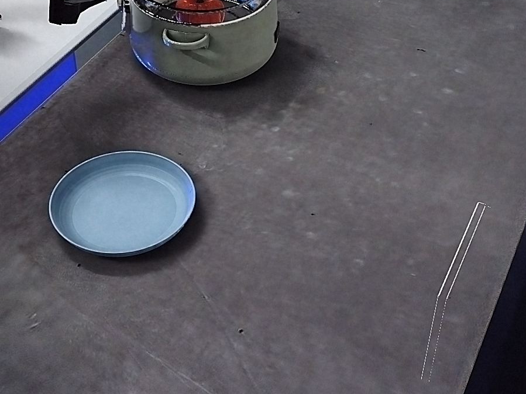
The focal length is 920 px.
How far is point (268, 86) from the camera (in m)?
1.53
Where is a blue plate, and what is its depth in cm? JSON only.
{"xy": [103, 217], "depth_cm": 127.0}
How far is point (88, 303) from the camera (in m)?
1.16
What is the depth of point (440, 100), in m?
1.54
